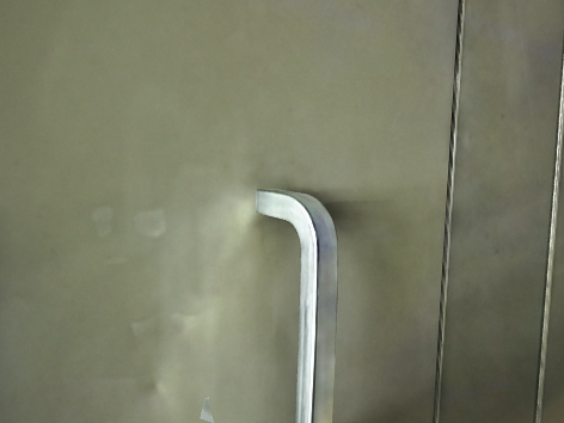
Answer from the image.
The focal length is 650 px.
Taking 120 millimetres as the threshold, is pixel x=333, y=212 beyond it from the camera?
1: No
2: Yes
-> 2
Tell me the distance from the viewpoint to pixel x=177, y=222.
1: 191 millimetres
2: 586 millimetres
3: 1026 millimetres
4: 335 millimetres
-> 1
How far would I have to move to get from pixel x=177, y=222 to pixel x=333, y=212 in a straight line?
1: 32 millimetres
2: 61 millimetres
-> 2
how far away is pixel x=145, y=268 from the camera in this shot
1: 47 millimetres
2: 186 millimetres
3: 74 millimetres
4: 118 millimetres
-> 2
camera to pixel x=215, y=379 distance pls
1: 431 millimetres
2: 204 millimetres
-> 2
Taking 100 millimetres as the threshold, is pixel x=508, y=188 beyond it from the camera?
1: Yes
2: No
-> 1
